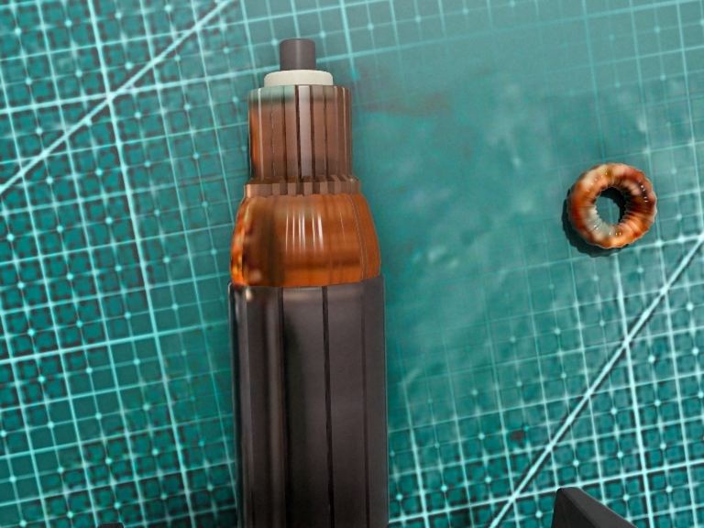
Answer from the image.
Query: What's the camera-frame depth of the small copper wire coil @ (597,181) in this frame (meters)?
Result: About 0.144 m.
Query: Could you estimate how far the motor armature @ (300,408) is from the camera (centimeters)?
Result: About 12.2 cm.
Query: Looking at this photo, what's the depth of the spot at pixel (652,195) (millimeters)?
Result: About 145 mm.
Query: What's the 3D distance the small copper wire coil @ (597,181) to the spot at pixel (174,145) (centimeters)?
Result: About 8.6 cm.
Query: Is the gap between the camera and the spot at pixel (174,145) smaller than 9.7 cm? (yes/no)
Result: No.
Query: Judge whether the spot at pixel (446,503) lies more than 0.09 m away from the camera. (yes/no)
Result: Yes.
